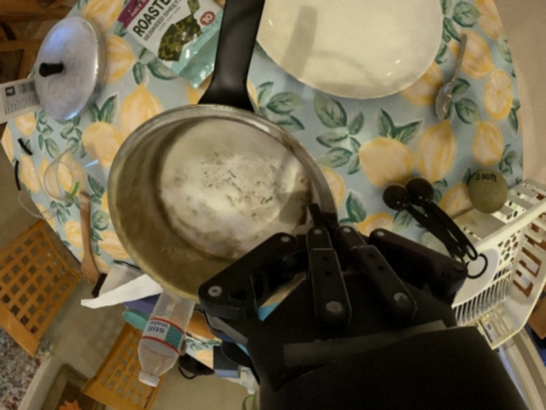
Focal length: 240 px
Input: If you stretched a string from the water bottle at column 153, row 348 straight to the silver pot lid at column 69, row 42, how long would it be?
Options: 11.9 in | 17.1 in
Output: 17.1 in
Input: If you stretched a string from the black measuring spoons at column 434, row 223 straight to the chair at column 56, row 289, how long would it be?
Options: 51.6 in | 90.7 in | 159.5 in | 29.3 in
Output: 51.6 in
Input: If you stretched a string from the white dish rack at column 490, row 231 straight to point column 373, row 89, how long would it be?
Options: 85.2 in | 42.0 in | 20.7 in | 10.2 in
Output: 10.2 in
Input: If you stretched a string from point column 18, row 255 straight to point column 306, row 115, how long would it be?
Options: 46.3 in | 164.1 in | 87.2 in
Output: 46.3 in
